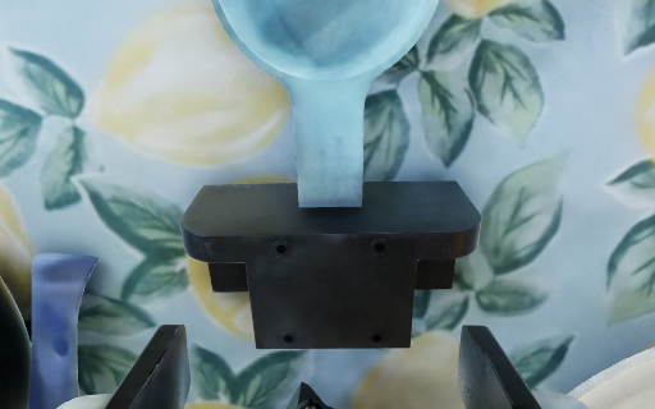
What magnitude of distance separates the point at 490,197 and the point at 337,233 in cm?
8.1

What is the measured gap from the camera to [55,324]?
17.7 cm

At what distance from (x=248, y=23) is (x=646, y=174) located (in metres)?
0.166

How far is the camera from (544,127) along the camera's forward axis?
17.6 centimetres

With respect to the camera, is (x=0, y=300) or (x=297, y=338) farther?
(x=0, y=300)

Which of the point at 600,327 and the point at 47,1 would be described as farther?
the point at 600,327

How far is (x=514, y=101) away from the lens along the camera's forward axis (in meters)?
0.174

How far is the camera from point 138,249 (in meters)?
0.193

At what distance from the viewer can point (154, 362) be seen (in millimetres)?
107

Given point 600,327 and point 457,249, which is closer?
point 457,249

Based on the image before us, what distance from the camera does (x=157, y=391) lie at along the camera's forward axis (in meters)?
0.105

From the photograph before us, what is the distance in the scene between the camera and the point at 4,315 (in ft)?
0.587

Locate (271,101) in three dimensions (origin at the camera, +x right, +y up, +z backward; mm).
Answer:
(-22, 40, -175)

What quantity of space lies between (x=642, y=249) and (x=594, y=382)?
0.062 meters

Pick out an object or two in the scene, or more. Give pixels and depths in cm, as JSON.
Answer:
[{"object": "blue utensil", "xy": [56, 322], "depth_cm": 17.7}]

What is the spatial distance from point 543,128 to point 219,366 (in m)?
0.175

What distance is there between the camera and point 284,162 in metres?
0.182

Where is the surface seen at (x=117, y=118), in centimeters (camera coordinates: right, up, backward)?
(-8.4, 3.4, -17.8)
